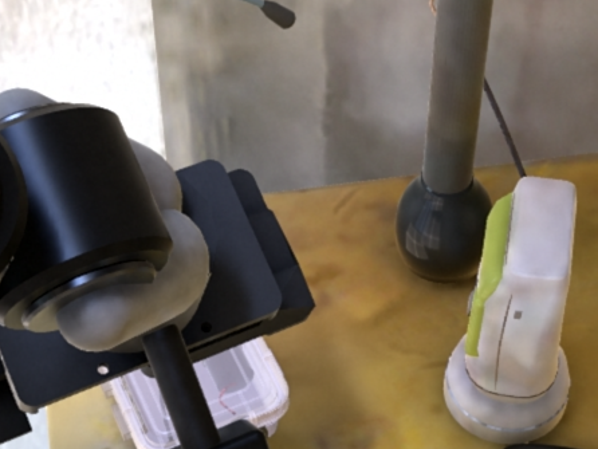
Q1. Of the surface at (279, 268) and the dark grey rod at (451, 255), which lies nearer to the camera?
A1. surface at (279, 268)

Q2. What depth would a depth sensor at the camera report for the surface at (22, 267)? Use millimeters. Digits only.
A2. 447

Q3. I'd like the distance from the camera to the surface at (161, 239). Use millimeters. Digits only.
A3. 463

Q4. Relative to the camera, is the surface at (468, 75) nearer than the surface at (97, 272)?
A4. no

